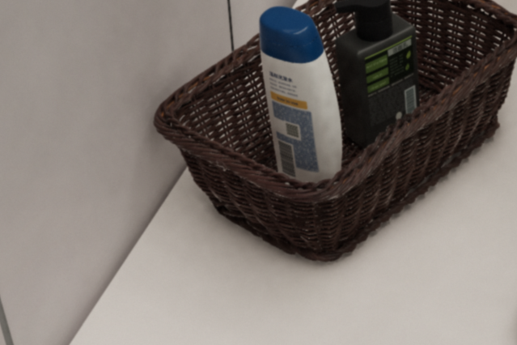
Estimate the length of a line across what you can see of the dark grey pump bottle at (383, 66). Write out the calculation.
Real span ≈ 6.8 cm
Edges: (338, 70), (417, 64)
Apparent span = √((417 − 338)² + (70 − 64)²) = 79 px
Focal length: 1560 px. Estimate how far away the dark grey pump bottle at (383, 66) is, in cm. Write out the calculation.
Distance from the camera = focal length × real span ÷ apparent span = 1560 × 6.8 ÷ 79 = 134.3 cm
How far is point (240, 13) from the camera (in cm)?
143.4
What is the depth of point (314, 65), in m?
1.216
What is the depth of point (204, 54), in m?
1.365
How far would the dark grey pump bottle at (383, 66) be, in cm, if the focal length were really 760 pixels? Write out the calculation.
Distance from the camera = focal length × real span ÷ apparent span = 760 × 6.8 ÷ 79 = 65.4 cm
